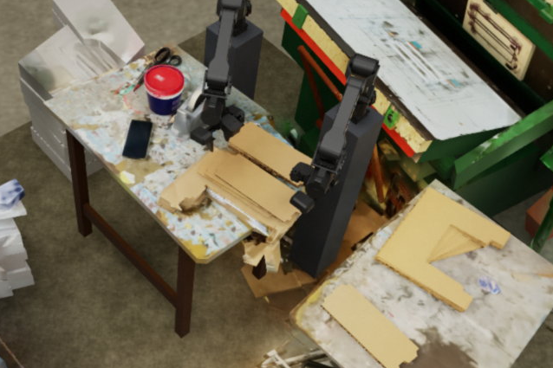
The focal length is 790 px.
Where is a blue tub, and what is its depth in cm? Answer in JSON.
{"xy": [155, 103], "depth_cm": 261.1}
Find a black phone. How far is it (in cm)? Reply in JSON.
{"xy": [135, 143], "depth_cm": 256.7}
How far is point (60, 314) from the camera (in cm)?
297.8
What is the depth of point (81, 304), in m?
3.014
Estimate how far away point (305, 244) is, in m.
3.071
